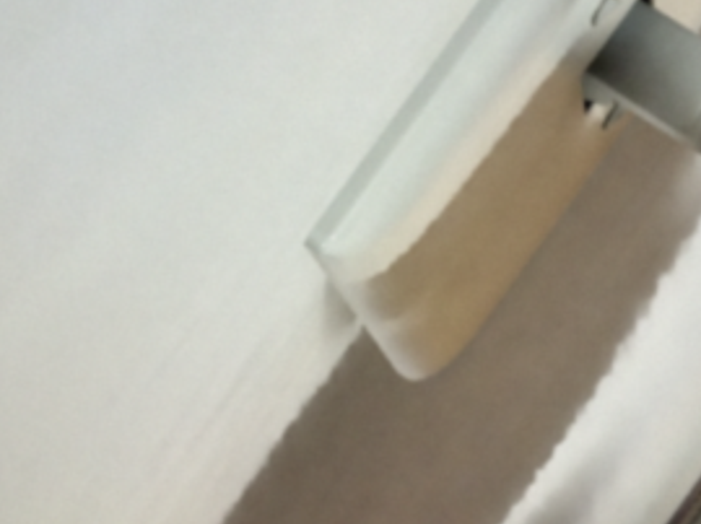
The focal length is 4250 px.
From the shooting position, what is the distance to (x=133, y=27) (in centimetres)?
22.7

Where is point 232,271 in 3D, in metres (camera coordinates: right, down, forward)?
(-0.008, 0.001, 0.306)

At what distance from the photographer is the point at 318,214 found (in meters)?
0.324

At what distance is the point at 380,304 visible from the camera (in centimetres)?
36.6

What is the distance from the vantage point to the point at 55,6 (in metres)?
0.208

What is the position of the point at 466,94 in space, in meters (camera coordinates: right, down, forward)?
(0.009, -0.013, 0.329)

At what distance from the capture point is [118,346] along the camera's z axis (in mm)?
284

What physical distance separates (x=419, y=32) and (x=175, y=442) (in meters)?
0.042

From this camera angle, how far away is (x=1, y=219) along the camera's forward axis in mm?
228

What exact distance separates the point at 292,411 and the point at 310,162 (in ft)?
0.268

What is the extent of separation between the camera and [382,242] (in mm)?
333

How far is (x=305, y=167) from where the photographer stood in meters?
0.305

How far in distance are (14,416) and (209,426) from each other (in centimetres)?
7.8

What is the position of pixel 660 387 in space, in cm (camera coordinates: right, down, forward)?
(6.5, 2.6, 88.7)

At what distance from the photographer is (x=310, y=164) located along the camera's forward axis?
0.307m
